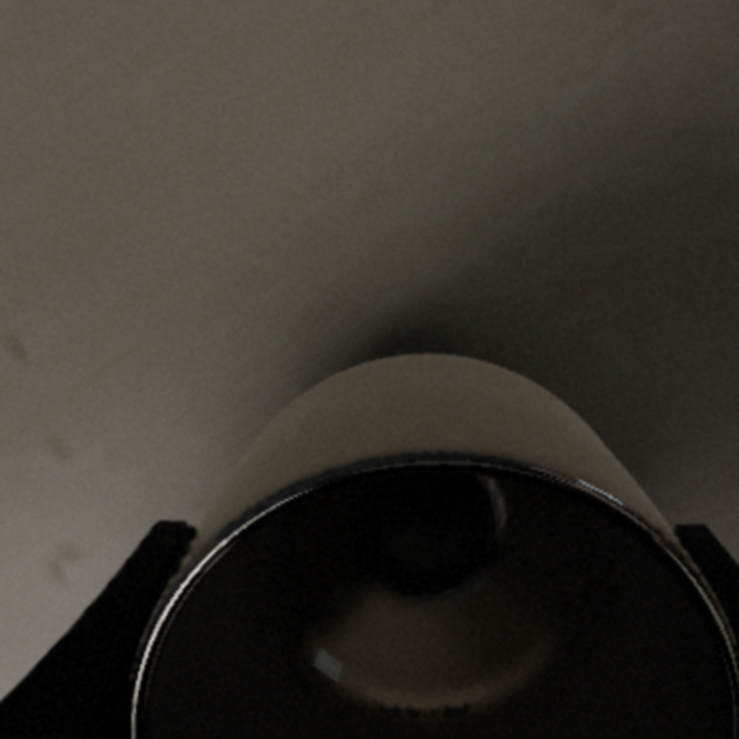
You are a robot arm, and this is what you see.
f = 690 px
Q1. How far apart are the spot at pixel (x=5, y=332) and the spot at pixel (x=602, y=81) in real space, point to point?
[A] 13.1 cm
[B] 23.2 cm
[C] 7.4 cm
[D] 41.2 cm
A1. A

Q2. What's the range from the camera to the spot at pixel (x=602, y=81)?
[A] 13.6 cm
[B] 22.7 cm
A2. A

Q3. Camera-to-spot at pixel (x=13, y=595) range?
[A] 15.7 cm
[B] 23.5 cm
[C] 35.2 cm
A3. A

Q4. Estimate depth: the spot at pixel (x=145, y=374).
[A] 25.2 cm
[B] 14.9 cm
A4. B

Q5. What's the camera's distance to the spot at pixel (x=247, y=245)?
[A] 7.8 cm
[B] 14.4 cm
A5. B

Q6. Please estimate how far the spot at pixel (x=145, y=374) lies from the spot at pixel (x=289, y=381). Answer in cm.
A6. 3.0 cm.

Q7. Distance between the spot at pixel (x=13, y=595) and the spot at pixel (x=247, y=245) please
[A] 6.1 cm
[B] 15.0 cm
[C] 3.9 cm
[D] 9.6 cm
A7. D

